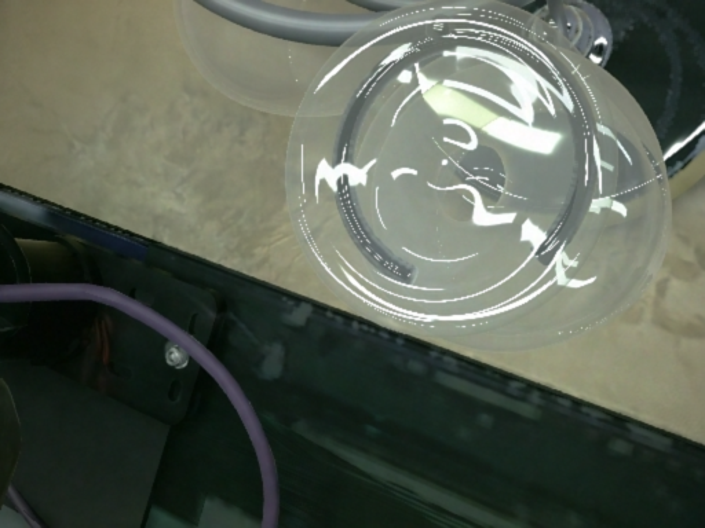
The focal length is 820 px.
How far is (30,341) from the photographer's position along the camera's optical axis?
1.306 ft

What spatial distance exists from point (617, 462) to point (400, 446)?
3.80 inches

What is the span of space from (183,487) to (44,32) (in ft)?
0.890

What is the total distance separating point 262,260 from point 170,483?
0.124m

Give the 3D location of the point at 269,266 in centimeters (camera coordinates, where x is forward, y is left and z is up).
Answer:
(41.6, 4.2, -0.1)

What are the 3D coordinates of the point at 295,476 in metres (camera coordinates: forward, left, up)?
(0.399, 0.028, -0.103)

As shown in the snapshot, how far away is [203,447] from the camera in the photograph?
1.370 feet

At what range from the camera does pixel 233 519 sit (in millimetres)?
409

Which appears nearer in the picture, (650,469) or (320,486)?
(650,469)

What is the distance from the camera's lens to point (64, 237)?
43.9 cm

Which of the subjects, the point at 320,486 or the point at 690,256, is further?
the point at 320,486

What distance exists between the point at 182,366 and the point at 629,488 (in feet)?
0.707

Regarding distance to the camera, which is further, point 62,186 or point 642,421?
point 62,186

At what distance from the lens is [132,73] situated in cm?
45.2

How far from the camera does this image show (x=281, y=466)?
1.318 feet

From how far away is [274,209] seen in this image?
1.366 ft

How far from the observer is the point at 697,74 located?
1.062 feet
